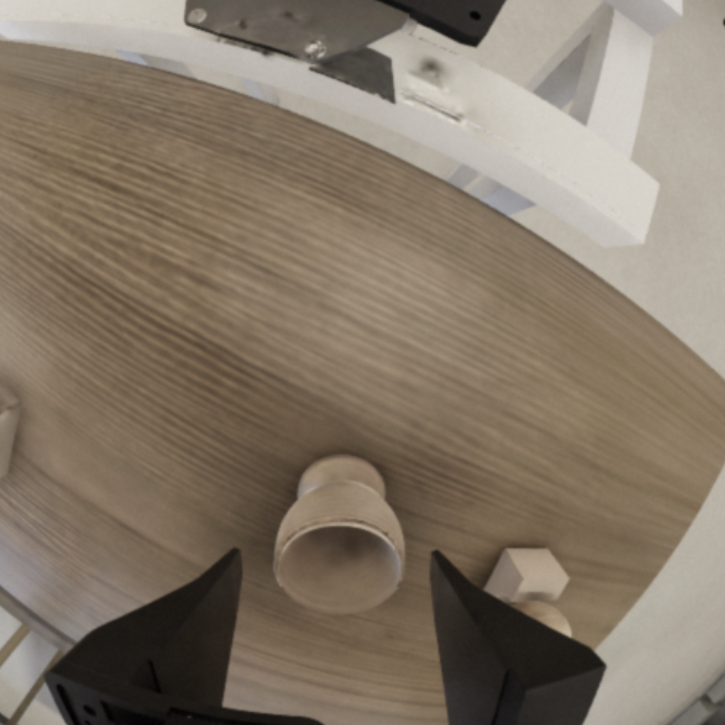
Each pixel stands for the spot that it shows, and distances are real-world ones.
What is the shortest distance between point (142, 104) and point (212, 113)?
40 mm

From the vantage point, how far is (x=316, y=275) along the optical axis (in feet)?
0.528

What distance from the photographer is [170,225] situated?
154 millimetres

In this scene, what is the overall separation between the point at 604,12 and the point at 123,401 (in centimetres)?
44.0

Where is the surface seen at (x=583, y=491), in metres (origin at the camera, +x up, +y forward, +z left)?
(-0.073, 0.189, -0.122)

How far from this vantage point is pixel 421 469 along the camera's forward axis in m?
0.181

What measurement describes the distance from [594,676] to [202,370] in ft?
0.579

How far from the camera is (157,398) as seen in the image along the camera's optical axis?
0.556 ft

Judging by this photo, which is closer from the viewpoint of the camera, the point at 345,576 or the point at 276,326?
the point at 345,576

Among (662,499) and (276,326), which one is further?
(662,499)

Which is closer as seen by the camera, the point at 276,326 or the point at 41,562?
the point at 276,326

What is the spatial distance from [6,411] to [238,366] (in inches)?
5.61

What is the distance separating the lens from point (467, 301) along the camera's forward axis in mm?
166

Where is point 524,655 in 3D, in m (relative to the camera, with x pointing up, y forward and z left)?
(-0.067, 0.068, -0.037)

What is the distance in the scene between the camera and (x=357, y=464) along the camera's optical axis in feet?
0.566

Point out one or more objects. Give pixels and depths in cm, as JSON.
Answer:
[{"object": "light wooden egg cup", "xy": [325, 541], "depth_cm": 14.7}, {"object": "light wooden arch block", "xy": [532, 576], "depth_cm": 16.7}]

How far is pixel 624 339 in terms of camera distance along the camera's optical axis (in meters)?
0.172

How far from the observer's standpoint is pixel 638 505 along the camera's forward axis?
0.639 feet
